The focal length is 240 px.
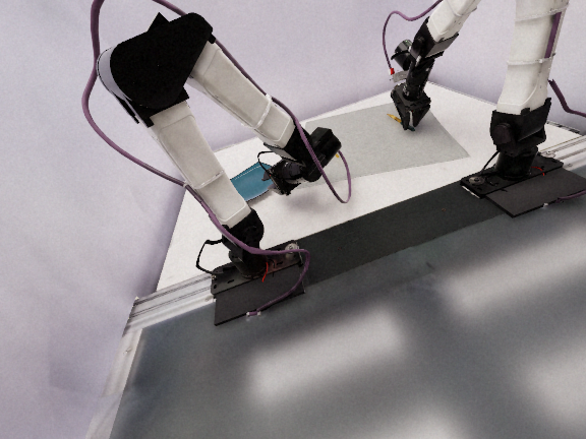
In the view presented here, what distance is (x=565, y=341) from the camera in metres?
0.272

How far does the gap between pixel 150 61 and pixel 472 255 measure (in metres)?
0.543

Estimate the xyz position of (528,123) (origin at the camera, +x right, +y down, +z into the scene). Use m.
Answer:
(0.448, -0.181, 0.397)

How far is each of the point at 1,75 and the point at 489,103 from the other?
1.263m

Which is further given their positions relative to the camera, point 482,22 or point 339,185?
point 482,22

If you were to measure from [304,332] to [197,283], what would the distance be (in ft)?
0.965

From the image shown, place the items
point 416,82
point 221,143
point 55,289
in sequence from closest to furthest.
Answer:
point 55,289
point 416,82
point 221,143

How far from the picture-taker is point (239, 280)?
20.40 inches

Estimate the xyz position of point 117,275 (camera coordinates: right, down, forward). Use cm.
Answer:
(-37.6, 12.5, 57.8)

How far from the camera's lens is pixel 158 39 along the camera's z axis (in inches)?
10.61

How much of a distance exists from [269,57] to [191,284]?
35.15 inches

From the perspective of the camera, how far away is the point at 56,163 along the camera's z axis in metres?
0.547

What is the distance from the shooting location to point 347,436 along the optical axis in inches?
11.52

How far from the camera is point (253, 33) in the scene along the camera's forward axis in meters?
0.915

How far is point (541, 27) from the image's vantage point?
323mm

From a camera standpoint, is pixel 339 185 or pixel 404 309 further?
pixel 339 185

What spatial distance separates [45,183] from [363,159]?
2.394 ft

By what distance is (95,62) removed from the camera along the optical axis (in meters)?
0.364

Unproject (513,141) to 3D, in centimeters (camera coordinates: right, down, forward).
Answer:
(43.5, -15.2, 41.6)

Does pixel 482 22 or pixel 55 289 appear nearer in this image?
pixel 55 289

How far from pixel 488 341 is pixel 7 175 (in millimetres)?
793

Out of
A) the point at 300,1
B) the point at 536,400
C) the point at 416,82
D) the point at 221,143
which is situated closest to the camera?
the point at 536,400

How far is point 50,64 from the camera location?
0.633 m
